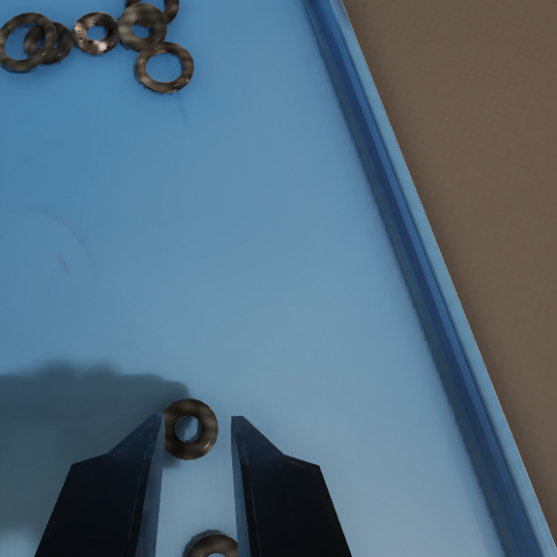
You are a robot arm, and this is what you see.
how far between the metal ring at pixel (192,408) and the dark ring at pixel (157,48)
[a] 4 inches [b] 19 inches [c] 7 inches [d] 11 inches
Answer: a
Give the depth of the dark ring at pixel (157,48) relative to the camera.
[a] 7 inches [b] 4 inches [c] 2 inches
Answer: a
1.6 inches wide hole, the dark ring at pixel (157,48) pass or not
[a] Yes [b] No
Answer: a
